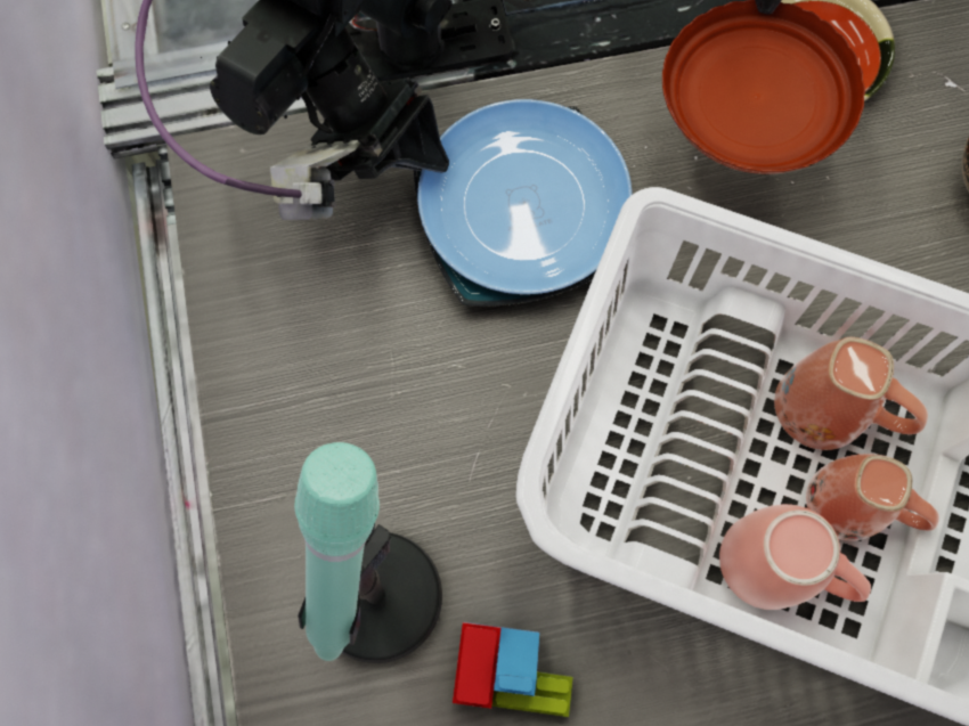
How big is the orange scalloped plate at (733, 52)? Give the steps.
Physical span ≈ 17.4 cm
Edges: (662, 75), (864, 99)
Apparent span = sqrt((864 - 662)^2 + (99 - 75)^2) = 203 px
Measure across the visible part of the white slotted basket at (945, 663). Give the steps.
Physical span ≈ 31.4 cm
Edges: (761, 643), (907, 272)
Apparent span = sqrt((907 - 761)^2 + (643 - 272)^2) = 399 px
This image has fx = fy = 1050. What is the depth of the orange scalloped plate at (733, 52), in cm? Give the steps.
Distance = focal length * physical span / apparent span = 1050 * 17.4 / 203 = 90.0 cm
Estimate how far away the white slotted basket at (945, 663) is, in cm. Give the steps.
Distance = focal length * physical span / apparent span = 1050 * 31.4 / 399 = 82.6 cm
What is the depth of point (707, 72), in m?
0.94
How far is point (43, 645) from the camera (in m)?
0.64
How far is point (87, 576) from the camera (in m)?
0.74
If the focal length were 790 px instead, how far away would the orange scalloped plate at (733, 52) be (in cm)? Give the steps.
Distance = focal length * physical span / apparent span = 790 * 17.4 / 203 = 67.7 cm
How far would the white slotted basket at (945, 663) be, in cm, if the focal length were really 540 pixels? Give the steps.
Distance = focal length * physical span / apparent span = 540 * 31.4 / 399 = 42.5 cm
